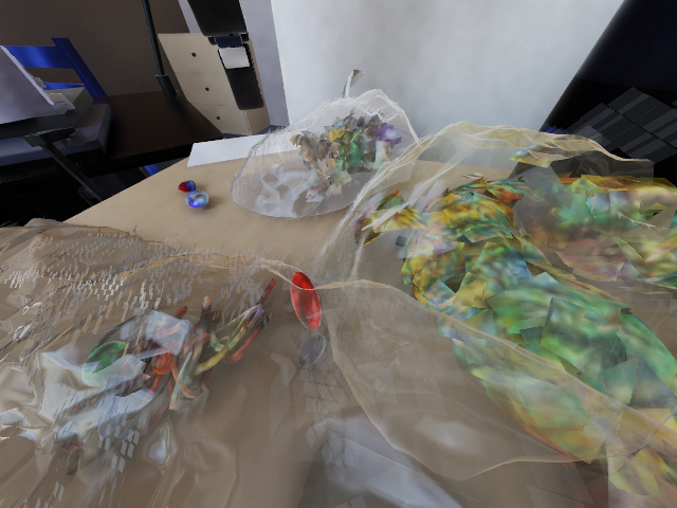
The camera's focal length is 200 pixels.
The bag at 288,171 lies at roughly 17.1 cm from the camera.
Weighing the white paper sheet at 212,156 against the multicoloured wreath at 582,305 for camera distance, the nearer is the multicoloured wreath.
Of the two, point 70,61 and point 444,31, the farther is point 70,61.
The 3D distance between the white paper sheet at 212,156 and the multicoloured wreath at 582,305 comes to 37.7 cm.
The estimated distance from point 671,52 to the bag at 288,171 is 24.5 cm.
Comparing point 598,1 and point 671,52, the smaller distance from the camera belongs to point 671,52.
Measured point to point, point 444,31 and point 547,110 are 17.7 cm apart.
